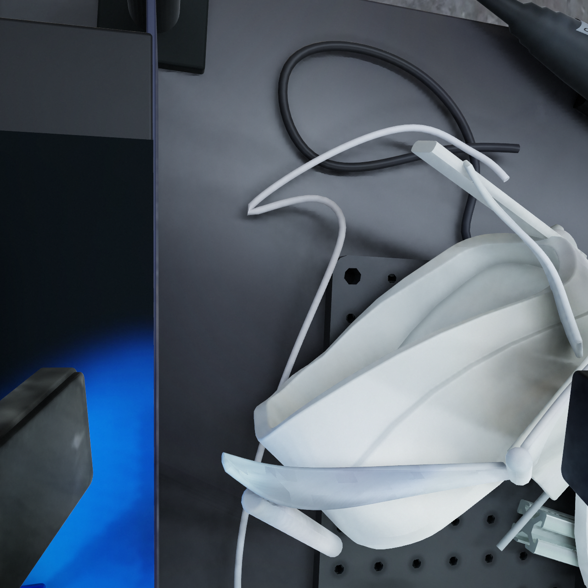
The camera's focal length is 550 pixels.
- end effector tip to the white vr headset at x=487, y=364 distance: 163 mm
- the point at x=208, y=570 lateral displacement from the gripper axis: 57 mm to the left
- the point at x=152, y=100 left-right relation to gripper: left
- Image up/down needed from the gripper's centerline for the point at x=152, y=100: up
